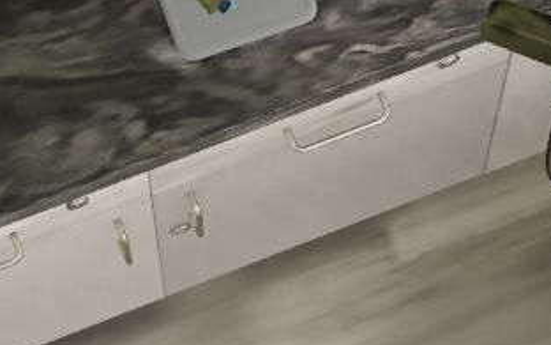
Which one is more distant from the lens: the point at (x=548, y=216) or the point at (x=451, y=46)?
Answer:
the point at (x=548, y=216)
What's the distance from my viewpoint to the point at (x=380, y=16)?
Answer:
4.10 m
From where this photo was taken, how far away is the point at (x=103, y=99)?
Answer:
4.08 m
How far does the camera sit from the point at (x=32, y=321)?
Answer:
4.64 m
